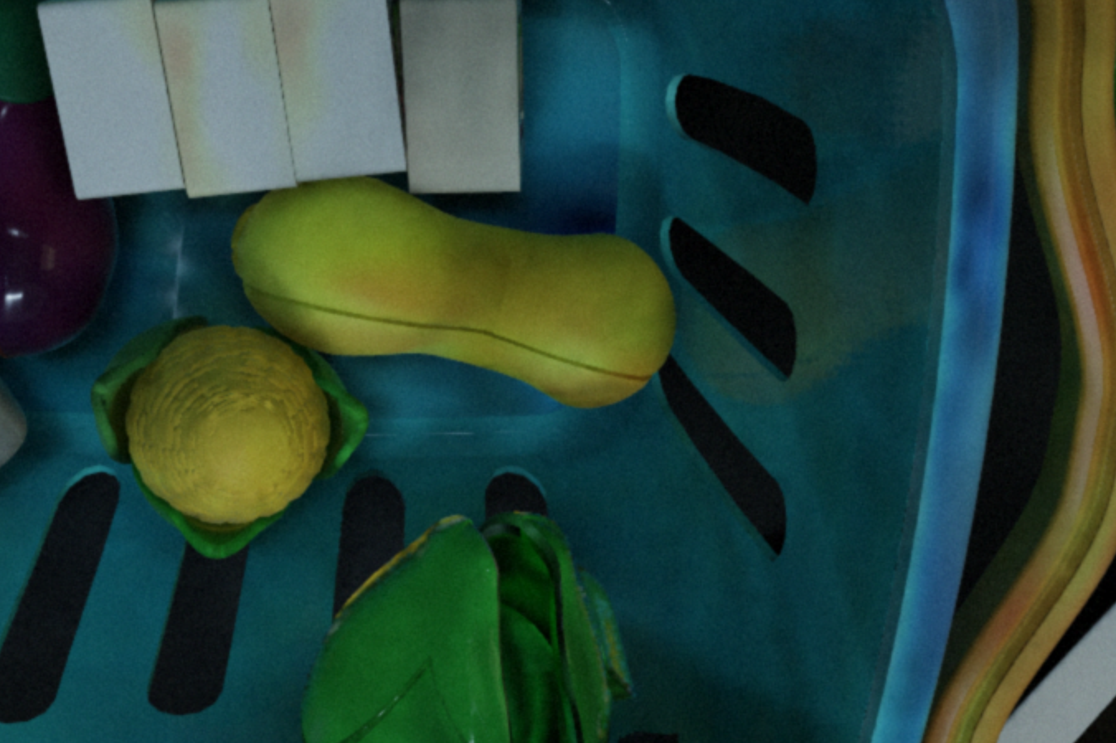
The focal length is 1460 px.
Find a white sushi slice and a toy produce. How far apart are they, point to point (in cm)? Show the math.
White sushi slice: pixel (215, 147), depth ≈ 27.6 cm
Toy produce: pixel (398, 261), depth ≈ 27.0 cm
Difference in the image plane ≈ 4.1 cm
Depth difference = 27.6 − 27.0 = 0.6 cm
Distance = √(difference in the image plane² + depth difference²) = √(4.1² + 0.6²) = 4.1 cm
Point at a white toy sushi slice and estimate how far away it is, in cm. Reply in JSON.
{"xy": [116, 42], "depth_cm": 26.9}
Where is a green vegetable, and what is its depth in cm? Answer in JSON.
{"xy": [413, 712], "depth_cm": 13.8}
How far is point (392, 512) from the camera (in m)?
0.348
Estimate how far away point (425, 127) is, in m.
0.274
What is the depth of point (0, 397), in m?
0.302
